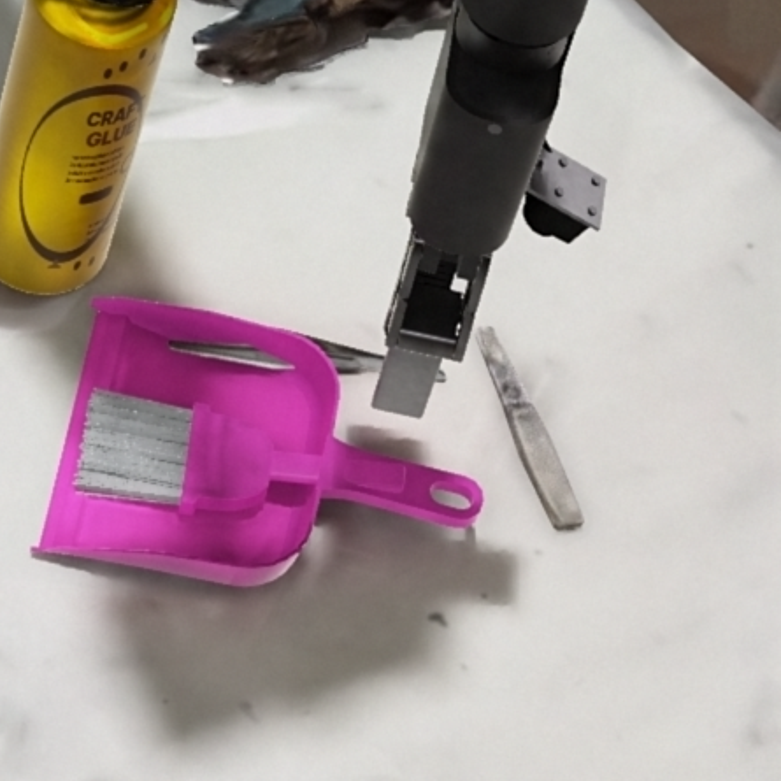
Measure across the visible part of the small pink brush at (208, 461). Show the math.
Real size ~ 10.0 cm
Edge pixels: (82, 436), (315, 483)
Size in the image = sqrt((315 - 82)**2 + (483 - 436)**2) = 238 px
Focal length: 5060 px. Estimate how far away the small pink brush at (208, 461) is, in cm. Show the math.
Depth = focal length * real size / size in the image = 5060 * 10.0 / 238 = 212.6 cm
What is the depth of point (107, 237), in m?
2.183
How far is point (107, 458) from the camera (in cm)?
213.9
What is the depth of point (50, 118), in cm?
209.5
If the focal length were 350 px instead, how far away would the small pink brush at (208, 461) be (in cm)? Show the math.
Depth = focal length * real size / size in the image = 350 * 10.0 / 238 = 14.7 cm
